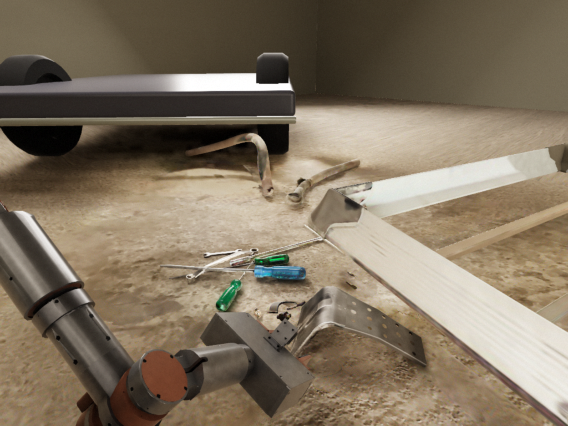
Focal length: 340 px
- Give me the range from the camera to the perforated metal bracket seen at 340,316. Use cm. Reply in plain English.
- 61.8 centimetres.
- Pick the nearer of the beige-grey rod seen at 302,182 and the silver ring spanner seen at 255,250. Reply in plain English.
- Closer: the silver ring spanner
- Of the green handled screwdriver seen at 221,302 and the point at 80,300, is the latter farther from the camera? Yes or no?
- no
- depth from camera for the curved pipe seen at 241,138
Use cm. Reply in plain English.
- 146.5 centimetres from the camera.
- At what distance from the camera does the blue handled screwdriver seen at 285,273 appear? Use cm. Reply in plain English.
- Estimated at 84.5 centimetres.
